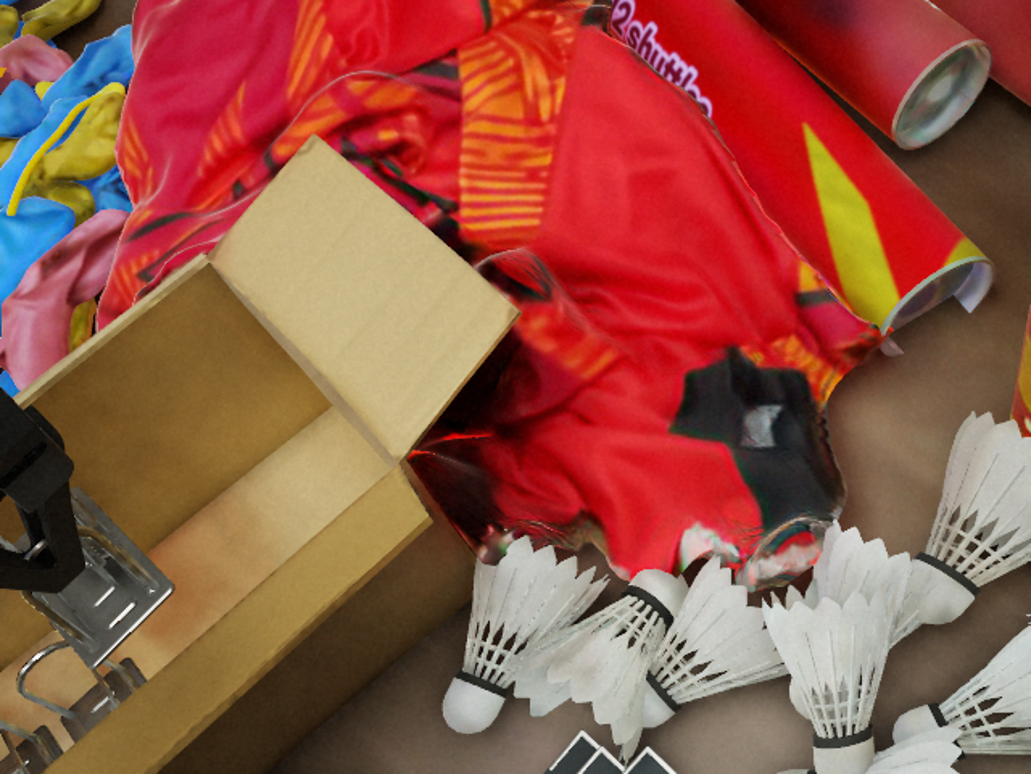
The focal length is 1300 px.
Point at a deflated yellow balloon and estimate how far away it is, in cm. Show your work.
Pixel: (79, 147)
Edge pixels: (64, 140), (101, 174)
Size in the image = √((101 − 64)² + (174 − 140)²) = 50 px
Actual size ≈ 3.1 cm
Depth = focal length × actual size ÷ size in the image = 1300 × 3.1 ÷ 50 = 80.6 cm
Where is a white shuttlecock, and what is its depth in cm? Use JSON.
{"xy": [616, 669], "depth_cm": 53.8}
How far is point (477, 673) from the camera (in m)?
0.559
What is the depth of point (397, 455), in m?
0.494
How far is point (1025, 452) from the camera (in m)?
0.516
